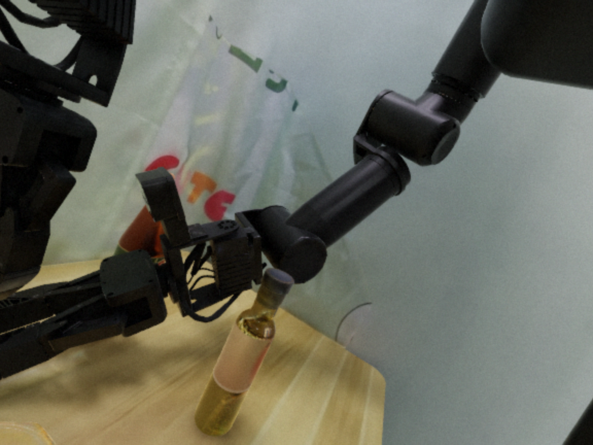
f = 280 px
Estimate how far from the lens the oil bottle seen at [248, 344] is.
The depth of the oil bottle seen at [248, 344] is 27.6 cm.
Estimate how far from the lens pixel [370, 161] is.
The depth of pixel [370, 161] is 40.9 cm.
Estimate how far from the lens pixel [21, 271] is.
The depth of pixel [21, 271] is 22.8 cm.
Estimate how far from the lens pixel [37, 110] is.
The depth of pixel [37, 110] is 19.4 cm.
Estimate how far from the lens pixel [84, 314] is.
The depth of pixel [84, 314] is 27.7 cm.
